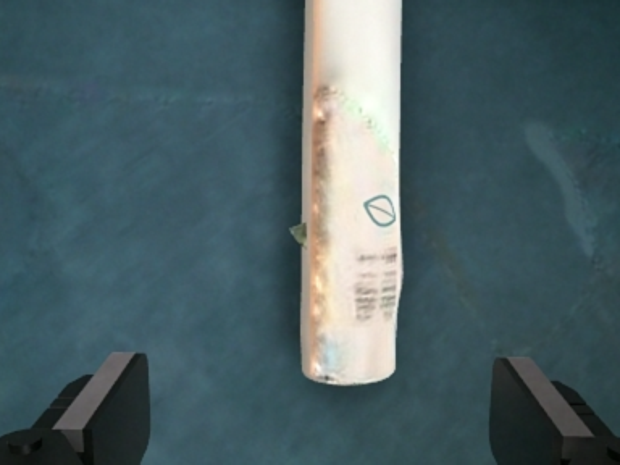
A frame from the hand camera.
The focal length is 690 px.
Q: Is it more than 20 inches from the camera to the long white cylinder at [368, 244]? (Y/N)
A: N
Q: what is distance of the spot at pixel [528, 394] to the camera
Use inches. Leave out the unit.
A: 5
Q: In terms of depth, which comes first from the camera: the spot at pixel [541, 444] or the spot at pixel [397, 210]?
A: spot at pixel [541, 444]
